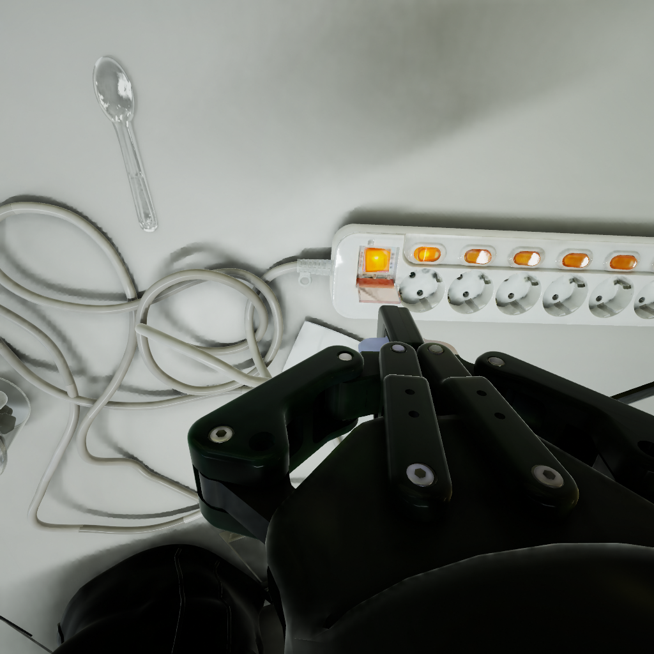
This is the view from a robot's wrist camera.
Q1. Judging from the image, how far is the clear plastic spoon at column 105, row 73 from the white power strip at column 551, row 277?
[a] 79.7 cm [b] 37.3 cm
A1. [b]

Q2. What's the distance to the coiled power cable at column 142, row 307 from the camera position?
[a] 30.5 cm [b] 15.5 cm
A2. [a]

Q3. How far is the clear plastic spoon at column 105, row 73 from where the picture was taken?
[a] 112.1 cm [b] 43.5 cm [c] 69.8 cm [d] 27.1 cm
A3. [d]

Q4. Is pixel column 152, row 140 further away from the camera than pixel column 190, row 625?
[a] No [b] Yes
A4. [a]

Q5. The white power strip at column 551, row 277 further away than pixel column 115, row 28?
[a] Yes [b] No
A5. [a]

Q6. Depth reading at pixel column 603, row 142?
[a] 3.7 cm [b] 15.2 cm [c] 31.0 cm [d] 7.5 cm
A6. [c]

